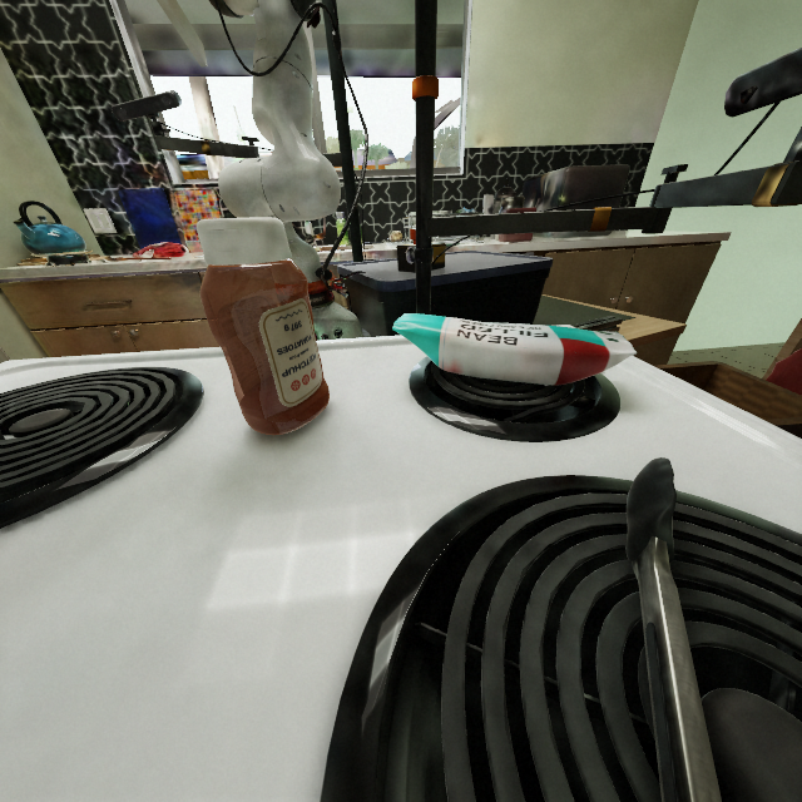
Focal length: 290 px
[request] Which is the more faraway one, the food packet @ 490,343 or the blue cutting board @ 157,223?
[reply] The blue cutting board
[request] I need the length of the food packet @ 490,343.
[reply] Approx. 6.8 in
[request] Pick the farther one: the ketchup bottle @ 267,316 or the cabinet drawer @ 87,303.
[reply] The cabinet drawer
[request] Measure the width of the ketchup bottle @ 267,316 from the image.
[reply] Approx. 2.7 in
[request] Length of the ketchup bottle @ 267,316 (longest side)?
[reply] Approx. 4.7 in
